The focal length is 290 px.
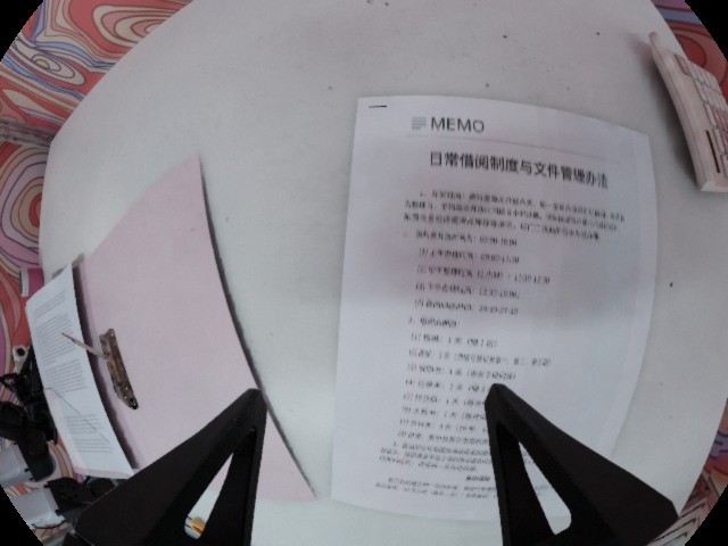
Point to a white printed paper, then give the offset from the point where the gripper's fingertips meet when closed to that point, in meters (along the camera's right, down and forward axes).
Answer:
(461, 246), offset (0.051, -0.060, 0.060)

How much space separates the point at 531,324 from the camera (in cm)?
14.6

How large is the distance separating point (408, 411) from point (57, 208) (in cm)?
64.7

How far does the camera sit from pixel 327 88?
0.174 meters

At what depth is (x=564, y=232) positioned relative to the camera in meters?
0.139

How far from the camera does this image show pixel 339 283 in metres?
0.176

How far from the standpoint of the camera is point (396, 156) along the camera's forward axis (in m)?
0.162

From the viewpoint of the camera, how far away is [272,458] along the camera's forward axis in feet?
0.625

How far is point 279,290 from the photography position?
186mm

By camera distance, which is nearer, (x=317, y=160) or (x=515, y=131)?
(x=515, y=131)

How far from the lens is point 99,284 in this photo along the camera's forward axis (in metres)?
0.252

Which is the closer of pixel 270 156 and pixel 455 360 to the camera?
pixel 455 360

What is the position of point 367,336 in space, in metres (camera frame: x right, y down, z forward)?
(0.002, 0.038, 0.170)

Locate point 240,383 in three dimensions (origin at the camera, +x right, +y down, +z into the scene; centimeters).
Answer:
(-9.2, 8.2, 19.1)

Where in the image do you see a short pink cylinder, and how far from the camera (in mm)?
(36, 279), 321 mm

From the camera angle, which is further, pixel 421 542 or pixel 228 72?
pixel 228 72

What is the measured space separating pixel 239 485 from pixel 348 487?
0.144m

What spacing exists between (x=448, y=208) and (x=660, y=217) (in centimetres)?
15.7

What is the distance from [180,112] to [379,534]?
0.425m
